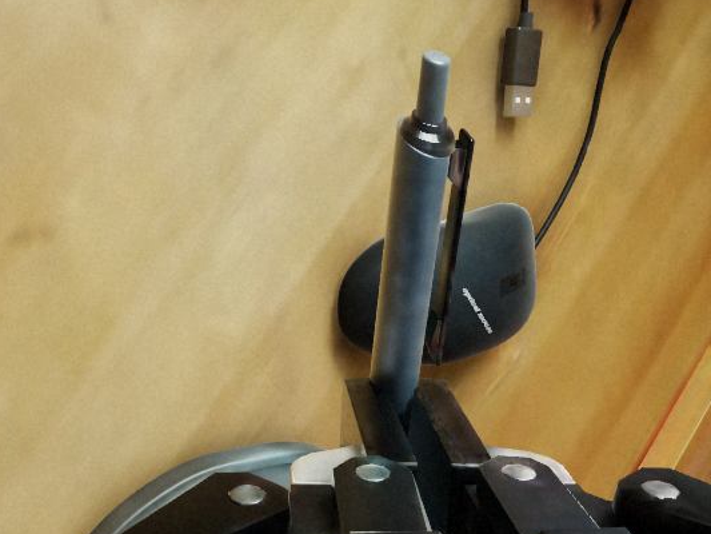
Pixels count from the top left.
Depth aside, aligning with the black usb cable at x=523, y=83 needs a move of 3.4in right and 2.0in up.
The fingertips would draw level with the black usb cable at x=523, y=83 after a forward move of 8.2in.
